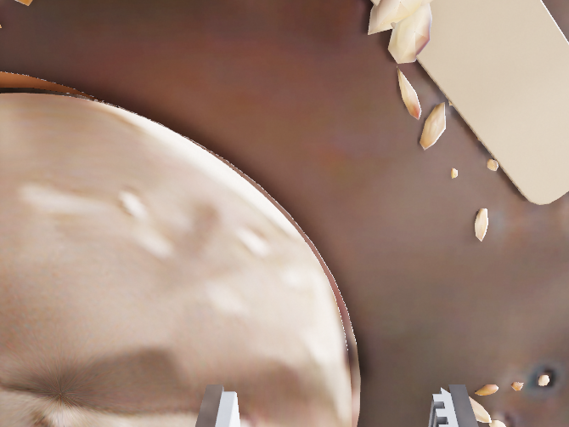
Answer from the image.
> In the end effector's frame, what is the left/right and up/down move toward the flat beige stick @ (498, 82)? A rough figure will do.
4 centimeters right, 6 centimeters up
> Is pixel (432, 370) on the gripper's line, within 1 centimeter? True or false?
false
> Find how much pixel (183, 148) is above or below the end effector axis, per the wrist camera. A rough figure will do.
5 centimeters up
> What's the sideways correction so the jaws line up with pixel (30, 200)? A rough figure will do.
7 centimeters left
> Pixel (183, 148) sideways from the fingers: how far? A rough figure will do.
3 centimeters left
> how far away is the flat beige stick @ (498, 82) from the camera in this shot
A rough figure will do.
13 centimeters
